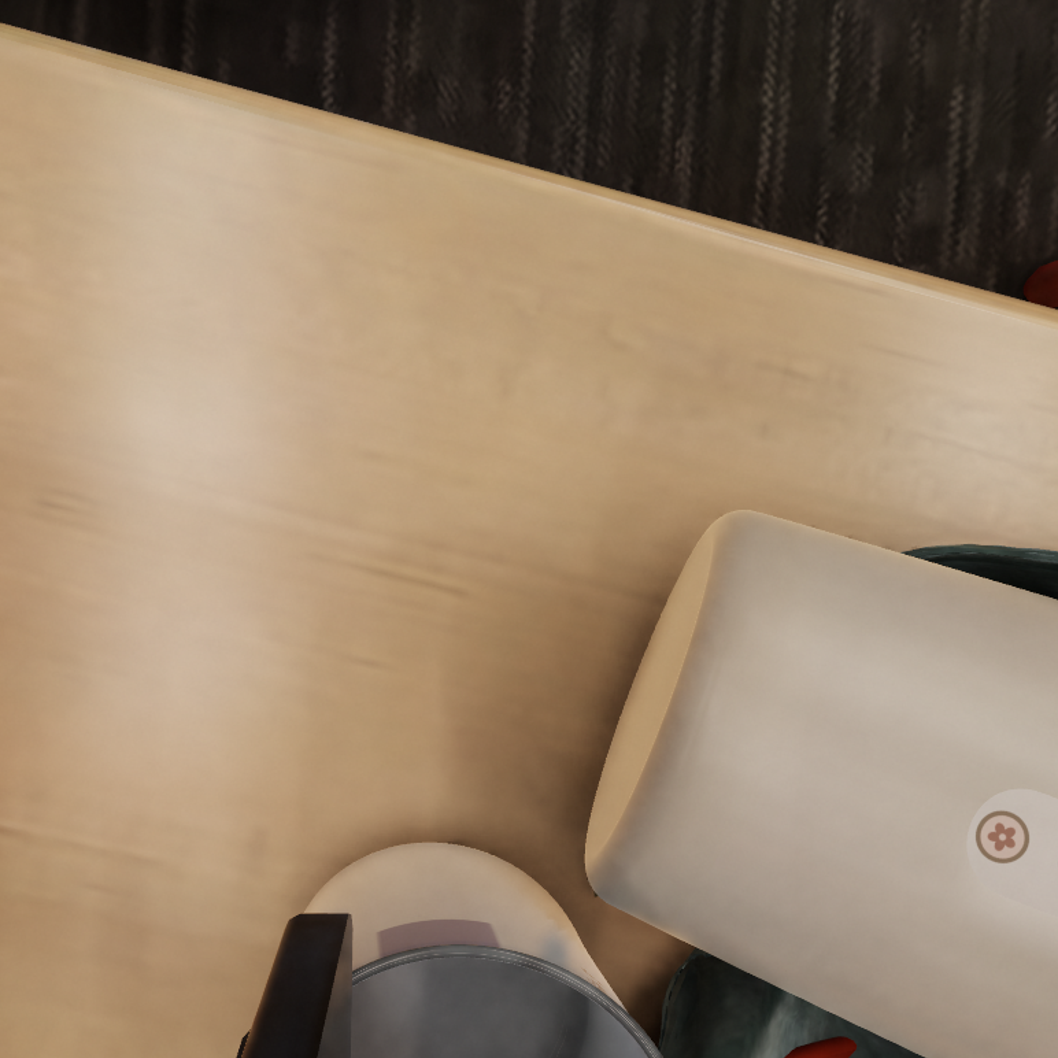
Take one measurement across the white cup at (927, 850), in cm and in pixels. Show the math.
True size ≈ 8.5 cm
Edges: (873, 1033), (1008, 585)
Size in the image = √((1008 - 873)² + (1033 - 585)²) = 468 px
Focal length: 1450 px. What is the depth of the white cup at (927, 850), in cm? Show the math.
Distance = focal length · true size / size in the image = 1450 · 8.5 / 468 = 26.3 cm
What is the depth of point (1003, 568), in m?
0.31
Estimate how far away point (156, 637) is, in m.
0.32
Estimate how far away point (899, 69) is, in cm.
128.9
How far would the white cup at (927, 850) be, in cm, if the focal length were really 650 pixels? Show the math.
Distance = focal length · true size / size in the image = 650 · 8.5 / 468 = 11.8 cm
